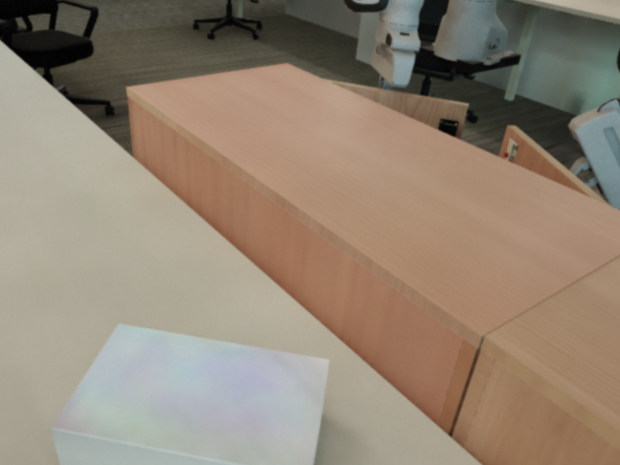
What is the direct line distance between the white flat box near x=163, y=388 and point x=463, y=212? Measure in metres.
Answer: I'd say 0.483 meters.
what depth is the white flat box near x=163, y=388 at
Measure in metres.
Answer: Roughly 0.581 meters from the viewpoint.
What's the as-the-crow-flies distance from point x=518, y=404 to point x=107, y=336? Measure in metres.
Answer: Estimated: 0.518 meters.
